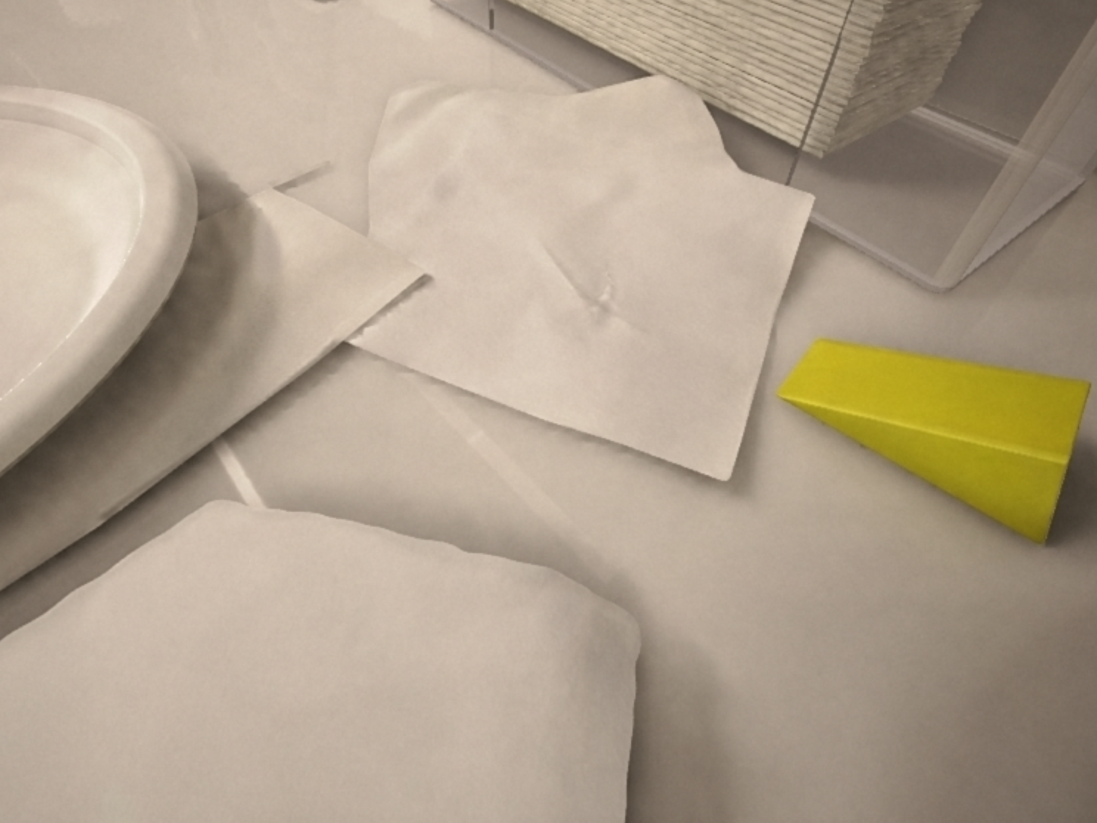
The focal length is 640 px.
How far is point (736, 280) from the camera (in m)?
0.200
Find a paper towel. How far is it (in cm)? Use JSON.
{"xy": [630, 201], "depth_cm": 22.1}
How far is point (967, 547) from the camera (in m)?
0.144
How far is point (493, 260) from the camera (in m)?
0.206
